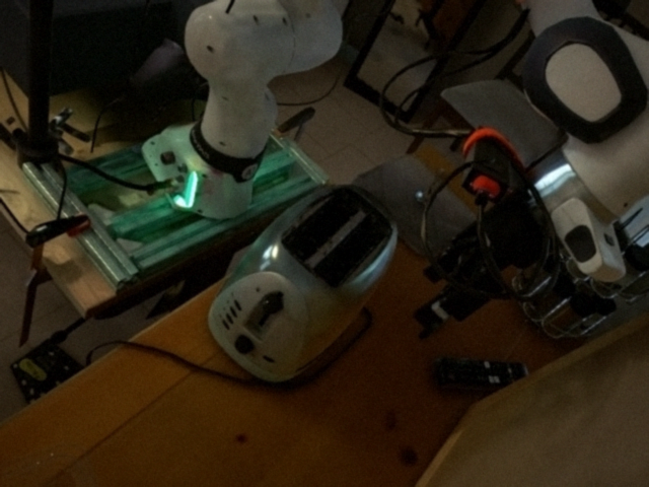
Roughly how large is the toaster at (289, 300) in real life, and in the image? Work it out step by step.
Actual size ≈ 28.7 cm
Opposite edges: (240, 366), (370, 193)
Size in the image = √((370 - 240)² + (366 - 193)²) = 216 px
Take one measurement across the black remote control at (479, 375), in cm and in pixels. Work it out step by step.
Actual size ≈ 4.6 cm
Opposite edges: (479, 389), (481, 360)
Size in the image = √((481 - 479)² + (389 - 360)²) = 29 px
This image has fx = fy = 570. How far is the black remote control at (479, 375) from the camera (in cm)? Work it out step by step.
Distance from the camera = focal length × actual size / size in the image = 570 × 4.6 / 29 = 90.4 cm
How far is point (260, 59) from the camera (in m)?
0.762
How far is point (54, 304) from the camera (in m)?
1.648
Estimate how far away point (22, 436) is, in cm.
61.7
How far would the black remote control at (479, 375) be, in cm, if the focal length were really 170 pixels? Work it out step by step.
Distance from the camera = focal length × actual size / size in the image = 170 × 4.6 / 29 = 27.0 cm
